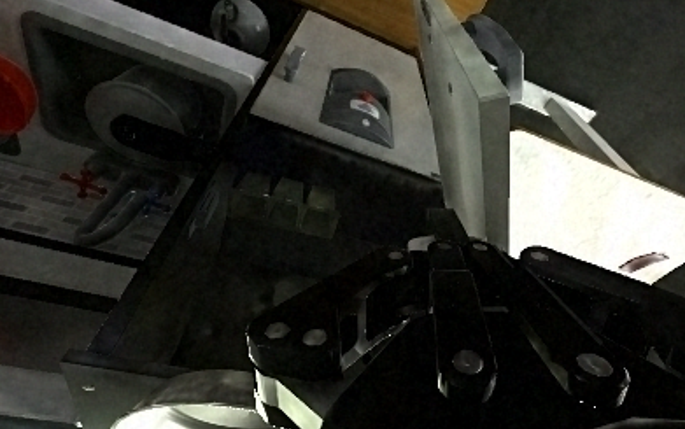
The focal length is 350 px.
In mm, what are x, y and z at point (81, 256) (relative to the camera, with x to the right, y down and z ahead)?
(-273, 43, 405)

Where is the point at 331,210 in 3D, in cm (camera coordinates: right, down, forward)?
(-0.9, -0.6, 44.0)

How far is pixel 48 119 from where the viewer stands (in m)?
0.535

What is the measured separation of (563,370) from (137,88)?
21.24 inches

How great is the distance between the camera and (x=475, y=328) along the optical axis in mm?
78

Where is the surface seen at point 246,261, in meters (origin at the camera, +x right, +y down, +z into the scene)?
(-0.155, 0.076, 0.609)

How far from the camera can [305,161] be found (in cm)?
46.0

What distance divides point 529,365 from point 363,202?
42.8 centimetres

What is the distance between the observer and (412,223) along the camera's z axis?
52.2cm

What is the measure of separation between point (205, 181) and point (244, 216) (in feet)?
0.448

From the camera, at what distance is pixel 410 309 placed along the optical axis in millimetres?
122

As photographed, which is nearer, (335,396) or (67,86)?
(335,396)

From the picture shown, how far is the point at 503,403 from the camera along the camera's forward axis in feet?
0.219

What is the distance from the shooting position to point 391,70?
71.0 cm

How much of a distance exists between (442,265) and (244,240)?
1.634 ft

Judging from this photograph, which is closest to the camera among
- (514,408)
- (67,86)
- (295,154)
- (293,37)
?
(514,408)

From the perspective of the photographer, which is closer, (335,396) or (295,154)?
(335,396)

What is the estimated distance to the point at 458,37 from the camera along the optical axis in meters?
0.137

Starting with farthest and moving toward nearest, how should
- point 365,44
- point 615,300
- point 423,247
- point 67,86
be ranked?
1. point 365,44
2. point 67,86
3. point 423,247
4. point 615,300

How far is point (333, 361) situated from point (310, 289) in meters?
0.024

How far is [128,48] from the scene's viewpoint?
0.452m

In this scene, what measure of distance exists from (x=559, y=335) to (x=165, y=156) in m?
0.538

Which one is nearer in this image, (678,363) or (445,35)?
(678,363)
